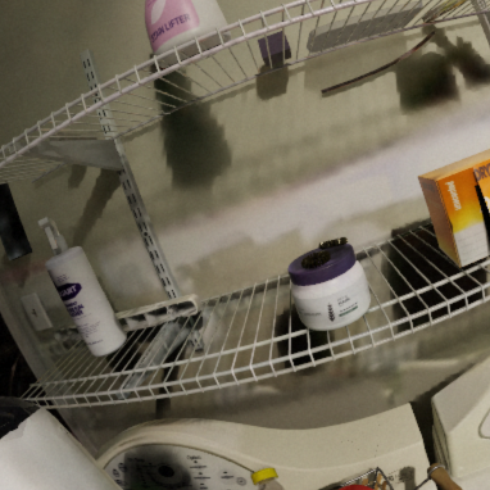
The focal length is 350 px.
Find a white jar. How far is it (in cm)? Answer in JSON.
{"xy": [317, 309], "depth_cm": 40.7}
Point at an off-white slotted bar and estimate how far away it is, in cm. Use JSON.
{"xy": [172, 307], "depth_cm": 66.2}
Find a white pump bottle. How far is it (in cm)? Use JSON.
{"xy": [80, 298], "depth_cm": 55.2}
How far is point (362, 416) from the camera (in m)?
0.776
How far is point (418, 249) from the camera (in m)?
0.686
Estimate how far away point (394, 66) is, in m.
0.624
